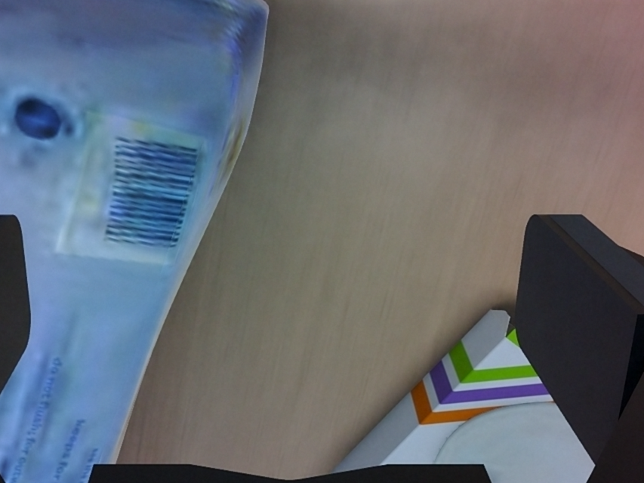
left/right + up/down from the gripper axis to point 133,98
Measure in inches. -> left 1.2 in / up 0.5 in
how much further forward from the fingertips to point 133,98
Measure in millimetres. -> 68 mm
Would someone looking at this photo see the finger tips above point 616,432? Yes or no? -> yes
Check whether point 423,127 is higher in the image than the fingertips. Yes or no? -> yes
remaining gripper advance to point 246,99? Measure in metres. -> 0.097 m
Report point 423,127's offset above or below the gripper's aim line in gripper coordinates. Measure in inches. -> down 0.5 in
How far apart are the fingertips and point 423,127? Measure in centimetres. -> 16.8 cm
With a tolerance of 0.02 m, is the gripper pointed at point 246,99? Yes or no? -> yes
